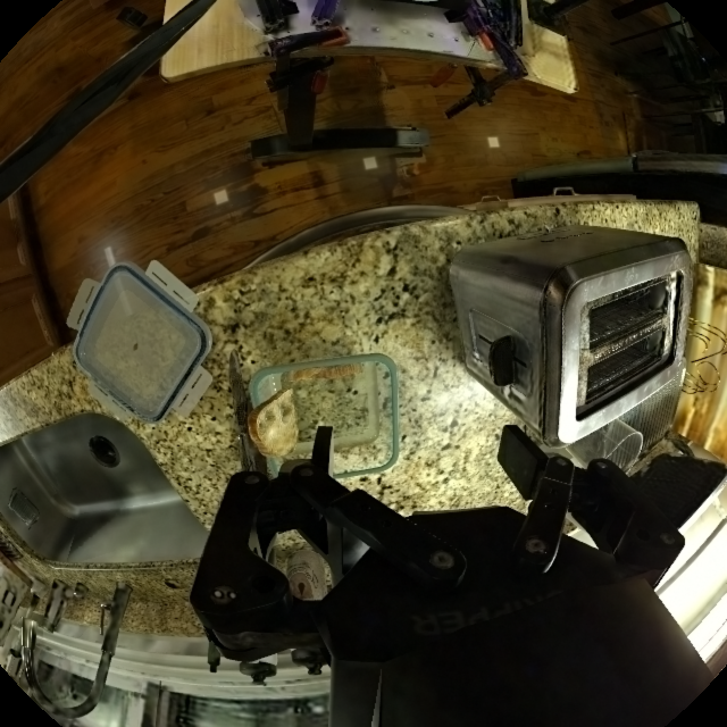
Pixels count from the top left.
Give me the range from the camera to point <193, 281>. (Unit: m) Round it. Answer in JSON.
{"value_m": 1.15}
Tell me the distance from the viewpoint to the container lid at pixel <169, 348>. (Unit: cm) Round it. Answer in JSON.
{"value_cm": 35}
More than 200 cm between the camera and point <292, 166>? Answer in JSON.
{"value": false}
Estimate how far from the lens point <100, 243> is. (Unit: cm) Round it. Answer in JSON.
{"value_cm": 99}
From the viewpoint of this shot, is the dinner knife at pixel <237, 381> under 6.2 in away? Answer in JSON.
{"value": false}
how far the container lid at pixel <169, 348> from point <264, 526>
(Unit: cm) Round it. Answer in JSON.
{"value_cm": 34}
